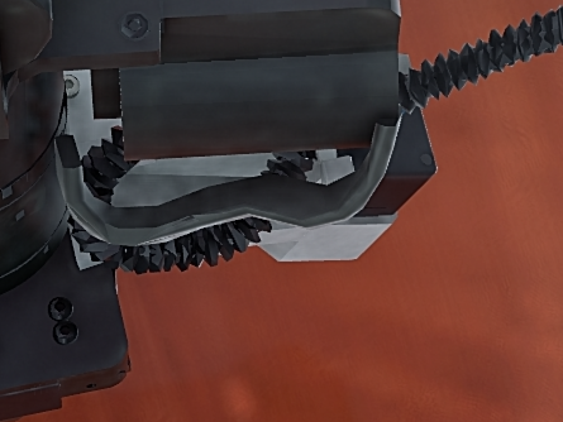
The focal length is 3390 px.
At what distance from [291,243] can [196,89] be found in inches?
5.14

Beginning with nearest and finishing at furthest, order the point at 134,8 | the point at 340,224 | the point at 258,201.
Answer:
the point at 134,8, the point at 258,201, the point at 340,224

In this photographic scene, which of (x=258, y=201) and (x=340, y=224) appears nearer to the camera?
(x=258, y=201)

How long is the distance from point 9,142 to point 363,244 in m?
0.142

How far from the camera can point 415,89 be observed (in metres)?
0.771

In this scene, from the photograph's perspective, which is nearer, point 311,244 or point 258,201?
point 258,201

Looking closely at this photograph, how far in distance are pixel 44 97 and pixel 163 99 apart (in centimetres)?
3.2

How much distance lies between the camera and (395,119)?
711 mm

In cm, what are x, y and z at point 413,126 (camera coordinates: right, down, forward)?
(3.2, -2.0, 81.3)

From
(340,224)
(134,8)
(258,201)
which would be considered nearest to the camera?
(134,8)

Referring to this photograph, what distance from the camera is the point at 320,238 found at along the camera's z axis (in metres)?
0.825

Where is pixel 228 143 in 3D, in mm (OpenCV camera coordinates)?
(-11, -14, 714)

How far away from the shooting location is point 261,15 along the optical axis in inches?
26.81

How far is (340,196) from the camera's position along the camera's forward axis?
0.723 meters

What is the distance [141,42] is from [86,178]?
87 millimetres

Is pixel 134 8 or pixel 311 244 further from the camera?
pixel 311 244

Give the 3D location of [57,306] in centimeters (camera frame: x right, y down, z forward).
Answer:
(-5.2, 2.2, 78.5)

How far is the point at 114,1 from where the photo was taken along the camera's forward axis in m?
0.679

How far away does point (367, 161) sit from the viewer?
718 millimetres

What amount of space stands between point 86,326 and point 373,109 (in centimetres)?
11.0

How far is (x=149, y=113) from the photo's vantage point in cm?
70.4

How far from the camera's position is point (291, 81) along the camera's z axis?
702 mm

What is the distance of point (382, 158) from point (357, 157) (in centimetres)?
8.9
